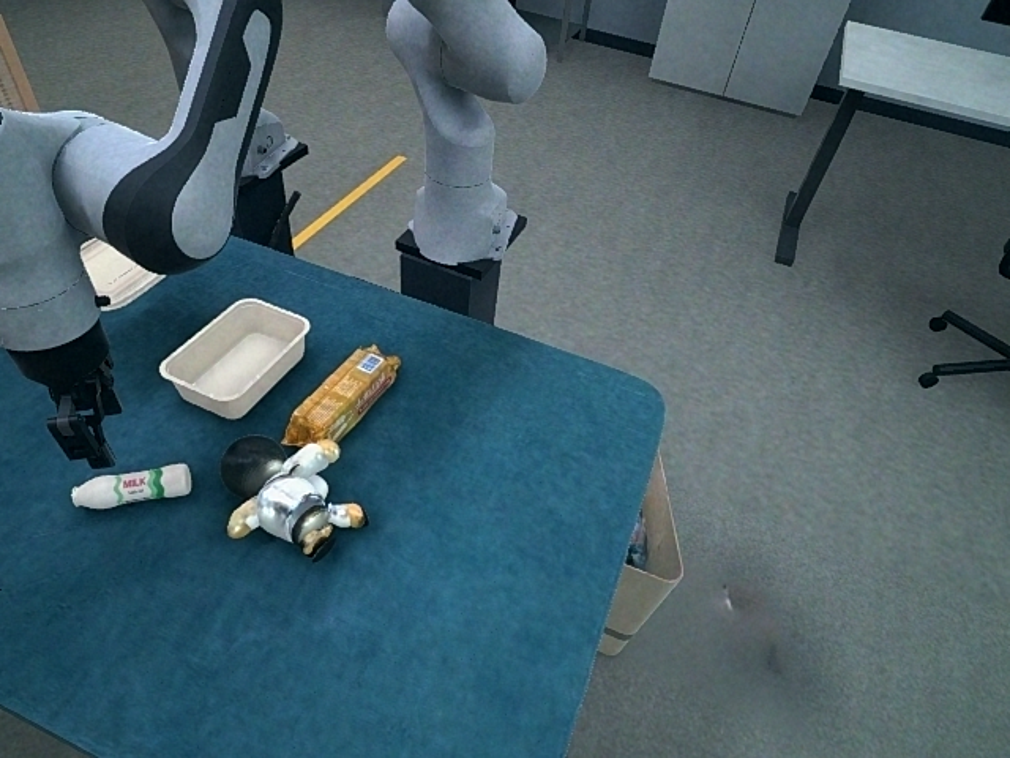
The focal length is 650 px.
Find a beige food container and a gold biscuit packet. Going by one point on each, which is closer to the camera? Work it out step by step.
Beige food container: pixel (226, 373), depth ≈ 91.1 cm
Gold biscuit packet: pixel (324, 409), depth ≈ 82.2 cm
Comparison: 82.2 < 91.1
Answer: gold biscuit packet
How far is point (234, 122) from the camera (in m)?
0.528
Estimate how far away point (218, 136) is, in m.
0.518
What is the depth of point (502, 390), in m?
0.946
